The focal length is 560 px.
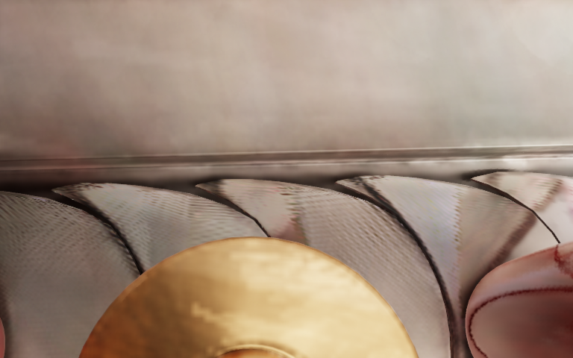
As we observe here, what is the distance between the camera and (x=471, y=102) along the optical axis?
1.011ft

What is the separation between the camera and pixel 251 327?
0.367 feet

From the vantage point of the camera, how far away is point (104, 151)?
11.48 inches

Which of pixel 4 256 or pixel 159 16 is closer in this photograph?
pixel 4 256

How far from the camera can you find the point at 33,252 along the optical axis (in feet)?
0.951

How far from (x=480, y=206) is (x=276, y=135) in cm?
11.8

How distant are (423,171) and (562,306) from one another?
0.143 meters

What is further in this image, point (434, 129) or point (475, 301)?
point (434, 129)

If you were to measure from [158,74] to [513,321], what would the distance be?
0.689 ft

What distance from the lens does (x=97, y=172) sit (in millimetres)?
311

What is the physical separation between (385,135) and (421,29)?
6.6 cm

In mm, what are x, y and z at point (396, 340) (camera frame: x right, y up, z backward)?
(24, -35, -122)

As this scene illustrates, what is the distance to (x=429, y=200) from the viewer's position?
307 mm

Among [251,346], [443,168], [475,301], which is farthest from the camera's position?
[443,168]

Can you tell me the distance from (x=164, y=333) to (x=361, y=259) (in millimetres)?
195

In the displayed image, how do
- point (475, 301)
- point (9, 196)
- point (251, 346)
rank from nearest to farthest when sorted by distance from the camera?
point (251, 346) → point (475, 301) → point (9, 196)

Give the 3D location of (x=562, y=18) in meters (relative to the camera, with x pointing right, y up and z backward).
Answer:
(0.158, 0.092, -0.322)

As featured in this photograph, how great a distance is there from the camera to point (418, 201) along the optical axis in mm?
307

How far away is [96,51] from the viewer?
0.303 m

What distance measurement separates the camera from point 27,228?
0.292 meters

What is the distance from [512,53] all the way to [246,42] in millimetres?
149

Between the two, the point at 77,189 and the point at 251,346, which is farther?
the point at 77,189

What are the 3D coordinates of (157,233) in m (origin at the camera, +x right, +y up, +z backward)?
(-0.068, -0.029, -0.295)
